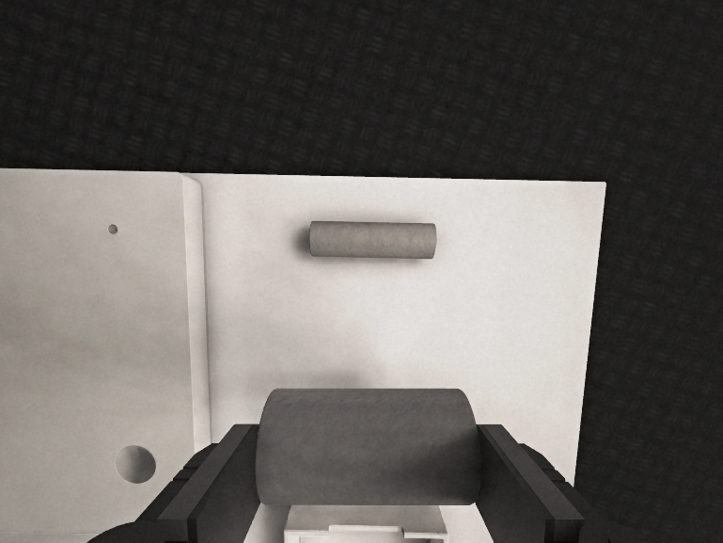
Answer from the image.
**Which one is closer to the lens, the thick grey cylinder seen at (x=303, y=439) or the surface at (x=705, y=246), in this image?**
The thick grey cylinder seen at (x=303, y=439)

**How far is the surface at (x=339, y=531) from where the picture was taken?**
14.3 cm

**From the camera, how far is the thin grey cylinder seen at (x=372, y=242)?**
12.8 cm

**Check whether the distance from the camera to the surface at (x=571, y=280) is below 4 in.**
No

